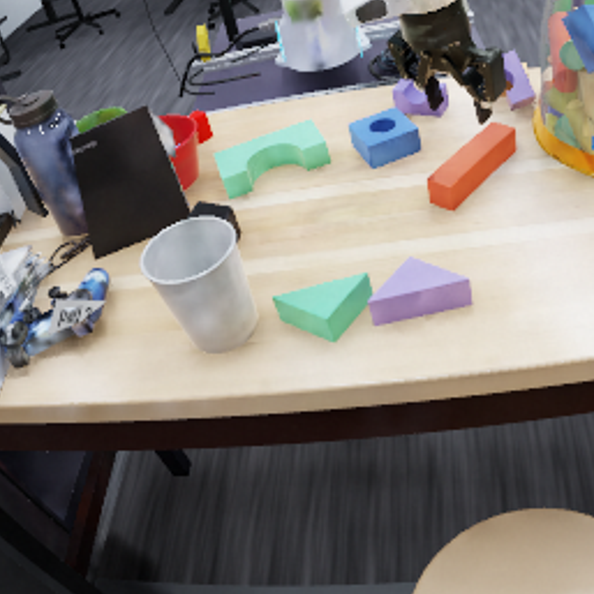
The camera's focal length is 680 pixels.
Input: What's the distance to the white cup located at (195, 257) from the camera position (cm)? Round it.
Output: 74 centimetres
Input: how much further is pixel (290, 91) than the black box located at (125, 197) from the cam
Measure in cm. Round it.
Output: 45 centimetres
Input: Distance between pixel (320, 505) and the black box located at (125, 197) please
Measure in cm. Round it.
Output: 113 centimetres
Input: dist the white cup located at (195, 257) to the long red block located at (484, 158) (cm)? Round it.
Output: 37 centimetres
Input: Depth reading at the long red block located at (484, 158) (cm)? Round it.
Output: 80 centimetres
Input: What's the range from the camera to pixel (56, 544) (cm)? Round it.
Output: 168 centimetres
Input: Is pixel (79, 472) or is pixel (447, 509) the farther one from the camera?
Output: pixel (79, 472)
